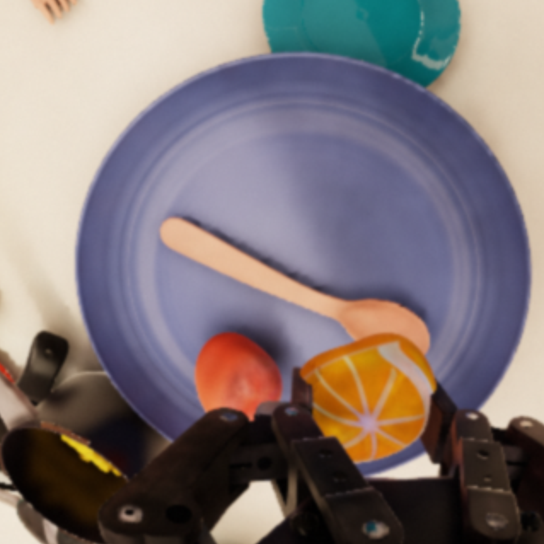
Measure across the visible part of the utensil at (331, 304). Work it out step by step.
True size ≈ 16.6 cm
Edge pixels: (160, 237), (429, 342)
Size in pixels = √((429 - 160)² + (342 - 237)²) = 289 px
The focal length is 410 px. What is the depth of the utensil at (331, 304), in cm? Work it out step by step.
Depth = focal length · true size / size in pixels = 410 · 16.6 / 289 = 23.6 cm
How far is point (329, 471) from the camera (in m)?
0.088
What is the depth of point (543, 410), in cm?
26.2
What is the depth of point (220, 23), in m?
0.182
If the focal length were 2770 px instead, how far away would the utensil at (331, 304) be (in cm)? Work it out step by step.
Depth = focal length · true size / size in pixels = 2770 · 16.6 / 289 = 159.1 cm
